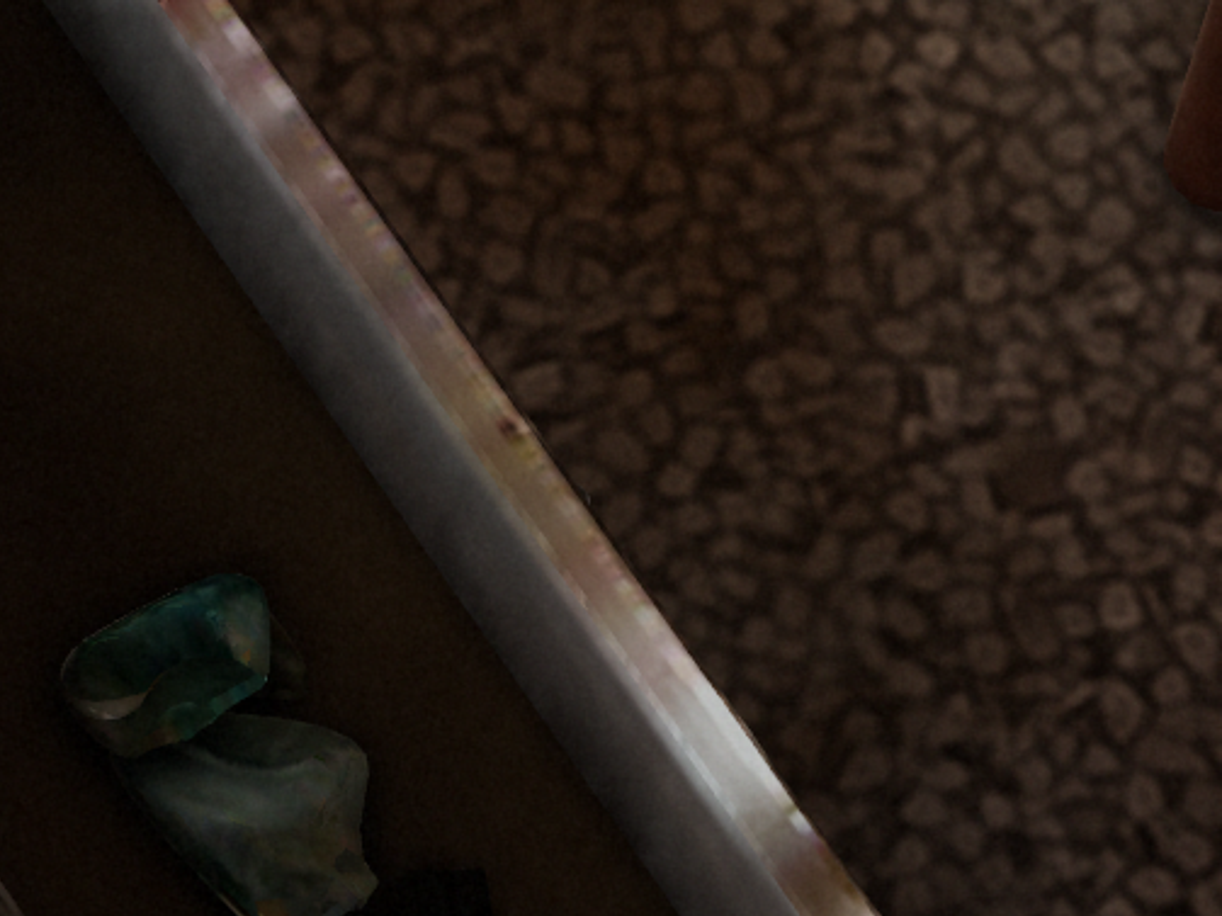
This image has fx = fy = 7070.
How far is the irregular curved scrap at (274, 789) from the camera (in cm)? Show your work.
Actual span ≈ 5.9 cm
Opposite edges: (194, 870), (333, 731)
Span in the image = sqrt((333 - 194)^2 + (870 - 731)^2) = 197 px
Distance = focal length * actual span / span in the image = 7070 * 5.9 / 197 = 211.7 cm
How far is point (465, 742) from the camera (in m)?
2.053
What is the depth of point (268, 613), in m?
2.050
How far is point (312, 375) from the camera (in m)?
2.077
